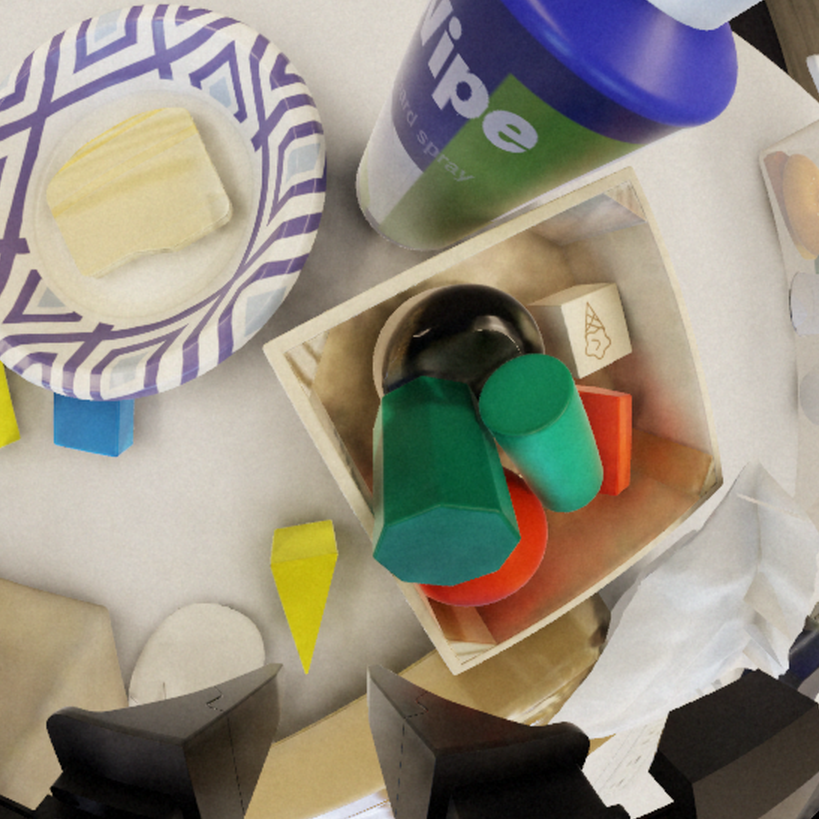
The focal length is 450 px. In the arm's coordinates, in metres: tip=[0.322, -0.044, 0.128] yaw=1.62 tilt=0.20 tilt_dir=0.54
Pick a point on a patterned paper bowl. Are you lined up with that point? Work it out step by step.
Patterned paper bowl: at (47, 304)
Spot straight below the gripper: (319, 607)
Offset right in the picture ≈ -0.107 m
Offset up in the picture ≈ 0.116 m
Picture right, in the arm's axes = (cos(yaw), sin(yaw)) = (cos(1.62), sin(1.62)) = (-0.049, 0.999)
Picture up, in the arm's axes = (-sin(yaw), cos(yaw)) = (-0.999, -0.049)
Move = offset right × picture right + offset up × picture up = -0.107 × (-0.049, 0.999) + 0.116 × (-0.999, -0.049) = (-0.111, -0.113) m
New position = tip + move = (0.322, -0.044) + (-0.111, -0.113) = (0.211, -0.157) m
Distance to move = √((-0.111)² + (-0.113)²) = 0.158 m
Lined up (within 0.02 m)? 0.158 ≥ 0.02, so no
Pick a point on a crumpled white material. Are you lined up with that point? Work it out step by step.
Crumpled white material: at (661, 638)
Spot straight below the gripper: (319, 607)
Offset right in the picture ≈ 0.129 m
Offset up in the picture ≈ -0.011 m
Picture right, in the arm's axes = (cos(yaw), sin(yaw)) = (cos(1.62), sin(1.62)) = (-0.049, 0.999)
Picture up, in the arm's axes = (-sin(yaw), cos(yaw)) = (-0.999, -0.049)
Move = offset right × picture right + offset up × picture up = 0.129 × (-0.049, 0.999) + (-0.011) × (-0.999, -0.049) = (0.005, 0.129) m
New position = tip + move = (0.322, -0.044) + (0.005, 0.129) = (0.327, 0.085) m
Distance to move = √(0.005² + 0.129²) = 0.129 m
Lined up (within 0.02 m)? 0.129 ≥ 0.02, so no
